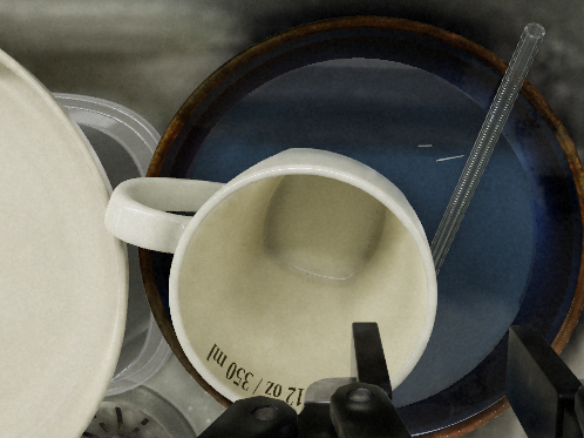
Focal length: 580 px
how much do we translate the arm in the plane at right angles to the fingers to target the clear straw at [514, 73]
Measure in millimetres.
Right by 52 millimetres, up by 82 millimetres.

Does the TCP fall short of the mug at [298, 322] after 230 millimetres along its heading? Reply YES or NO.
NO.

Horizontally speaking, is the mug at [298, 322] right of the tool tip? Reply YES or NO.
NO.

What's the straight-line gap from fingertip to the point at [402, 301], in millimetres?
75 millimetres.

how much further forward from the jaw tips to the clear straw at [514, 73]
Measure in millimetres.
110 millimetres.

